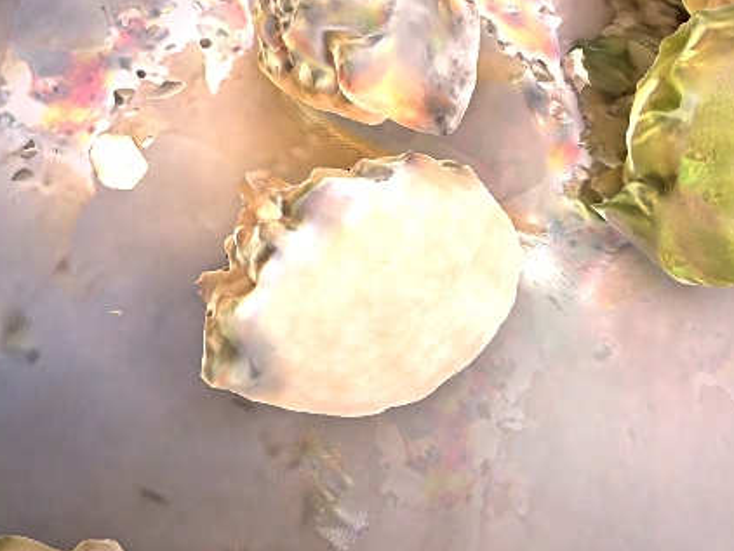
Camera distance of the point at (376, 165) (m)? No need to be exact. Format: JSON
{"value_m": 0.27}
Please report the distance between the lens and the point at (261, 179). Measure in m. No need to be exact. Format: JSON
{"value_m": 0.33}
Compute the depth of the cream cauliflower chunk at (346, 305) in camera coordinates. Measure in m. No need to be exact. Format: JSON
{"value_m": 0.26}
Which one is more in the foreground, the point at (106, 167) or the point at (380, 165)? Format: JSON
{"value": "point at (380, 165)"}
